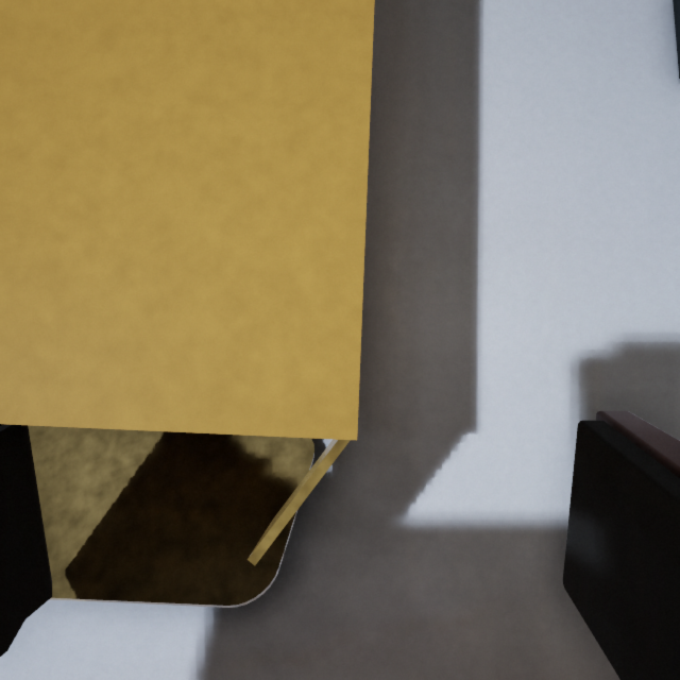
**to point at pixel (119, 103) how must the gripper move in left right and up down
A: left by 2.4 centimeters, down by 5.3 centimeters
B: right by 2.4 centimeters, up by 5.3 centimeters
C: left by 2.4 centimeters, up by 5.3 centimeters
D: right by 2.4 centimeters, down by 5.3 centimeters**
C: left by 2.4 centimeters, up by 5.3 centimeters

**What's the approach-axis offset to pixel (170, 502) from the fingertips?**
1.6 centimeters.

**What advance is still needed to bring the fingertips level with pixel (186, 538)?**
1.2 centimeters.

